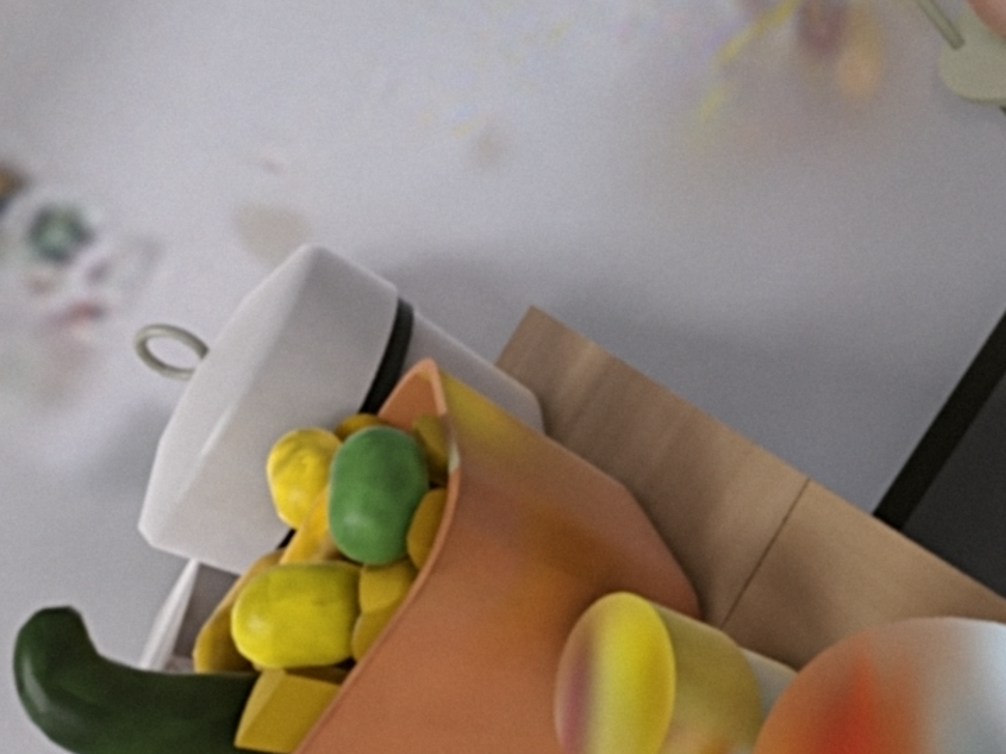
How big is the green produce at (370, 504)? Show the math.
Real span ≈ 5.2 cm
Edges: (352, 558), (397, 429)
Span in pixels = √((397 − 352)² + (558 − 429)²) = 137 px
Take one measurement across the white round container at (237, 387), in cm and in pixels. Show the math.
Real span ≈ 22.9 cm
Edges: (149, 542), (319, 244)
Span in pixels = √((319 − 149)² + (542 − 244)²) = 343 px
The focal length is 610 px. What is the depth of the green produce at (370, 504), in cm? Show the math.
Distance from the camera = focal length × real span ÷ span in pixels = 610 × 5.2 ÷ 137 = 23.2 cm
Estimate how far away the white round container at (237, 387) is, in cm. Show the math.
Distance from the camera = focal length × real span ÷ span in pixels = 610 × 22.9 ÷ 343 = 40.7 cm
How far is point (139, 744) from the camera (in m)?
0.233
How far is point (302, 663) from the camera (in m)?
0.232
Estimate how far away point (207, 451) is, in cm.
36.8
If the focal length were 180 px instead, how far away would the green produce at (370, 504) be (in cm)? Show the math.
Distance from the camera = focal length × real span ÷ span in pixels = 180 × 5.2 ÷ 137 = 6.8 cm
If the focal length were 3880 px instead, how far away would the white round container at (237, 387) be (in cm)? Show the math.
Distance from the camera = focal length × real span ÷ span in pixels = 3880 × 22.9 ÷ 343 = 259.0 cm
